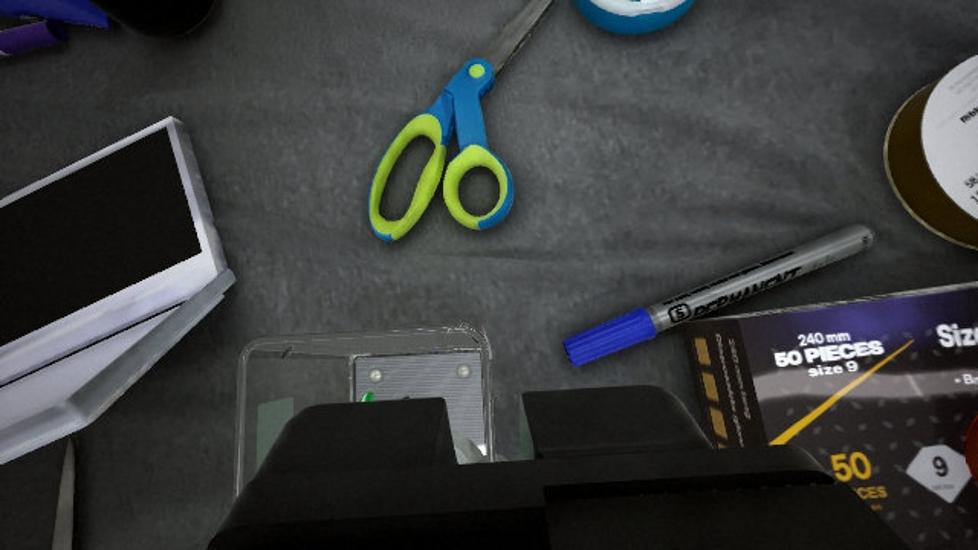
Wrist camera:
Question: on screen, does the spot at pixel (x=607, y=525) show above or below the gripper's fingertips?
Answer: Below.

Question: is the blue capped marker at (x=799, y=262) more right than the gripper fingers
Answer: yes

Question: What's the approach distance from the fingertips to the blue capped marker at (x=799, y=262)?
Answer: Roughly 0.068 meters.

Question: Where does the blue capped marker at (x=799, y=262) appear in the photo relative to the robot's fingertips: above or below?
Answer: Above.

